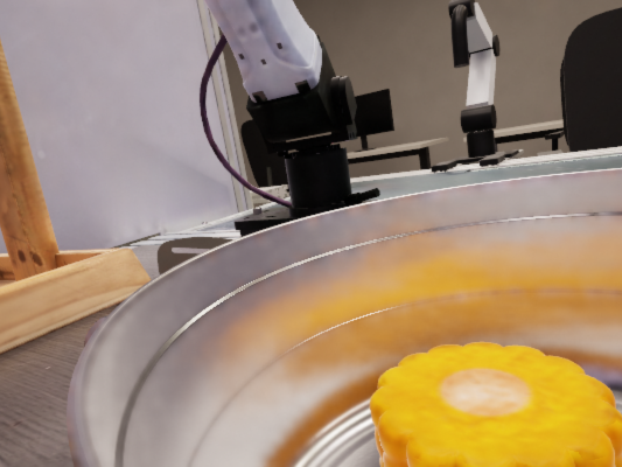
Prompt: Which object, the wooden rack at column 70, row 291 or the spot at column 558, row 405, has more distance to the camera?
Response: wooden rack at column 70, row 291

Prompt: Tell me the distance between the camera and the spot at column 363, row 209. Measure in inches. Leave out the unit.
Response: 5.1

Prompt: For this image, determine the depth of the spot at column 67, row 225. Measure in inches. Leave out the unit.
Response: 21.9

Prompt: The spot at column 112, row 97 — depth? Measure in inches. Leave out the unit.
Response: 24.2

